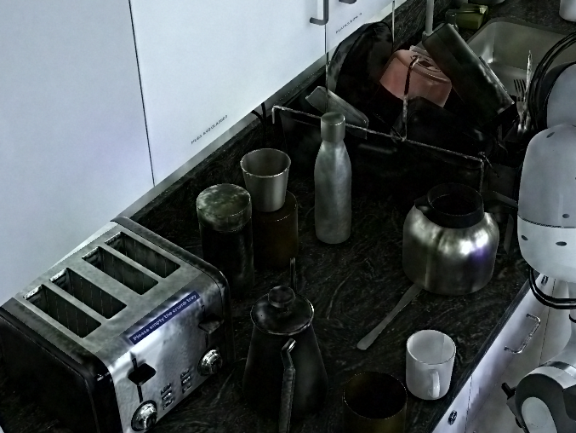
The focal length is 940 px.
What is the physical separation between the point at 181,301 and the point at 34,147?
48.7cm

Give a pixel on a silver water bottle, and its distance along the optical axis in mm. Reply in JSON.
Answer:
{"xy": [336, 226], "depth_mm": 1734}

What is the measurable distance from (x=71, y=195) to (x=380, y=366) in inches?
27.09

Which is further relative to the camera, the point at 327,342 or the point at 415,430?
the point at 327,342

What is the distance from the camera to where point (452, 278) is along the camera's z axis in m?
1.621

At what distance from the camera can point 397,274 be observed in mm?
1697

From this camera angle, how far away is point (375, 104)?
6.630ft

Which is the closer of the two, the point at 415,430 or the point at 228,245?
the point at 415,430

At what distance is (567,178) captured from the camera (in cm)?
114.6

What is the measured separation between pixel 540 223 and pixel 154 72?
1.662 feet

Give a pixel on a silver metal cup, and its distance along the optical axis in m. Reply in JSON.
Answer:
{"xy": [270, 185], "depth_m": 1.616}

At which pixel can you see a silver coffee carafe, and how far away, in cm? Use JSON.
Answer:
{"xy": [436, 232], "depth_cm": 159.7}

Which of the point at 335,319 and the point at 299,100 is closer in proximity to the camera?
the point at 335,319

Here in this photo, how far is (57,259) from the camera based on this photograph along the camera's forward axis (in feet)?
3.390

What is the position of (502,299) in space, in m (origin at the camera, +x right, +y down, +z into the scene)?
(0.366, 0.141, 1.641)

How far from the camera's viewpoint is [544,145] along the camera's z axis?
45.65 inches

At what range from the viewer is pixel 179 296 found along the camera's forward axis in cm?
138.5

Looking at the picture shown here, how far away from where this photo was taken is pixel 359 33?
1818 mm

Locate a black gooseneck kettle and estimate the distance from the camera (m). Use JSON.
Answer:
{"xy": [272, 388], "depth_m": 1.416}

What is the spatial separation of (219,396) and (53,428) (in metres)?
0.258

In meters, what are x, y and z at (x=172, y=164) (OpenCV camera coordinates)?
(-0.143, -0.064, 1.161)
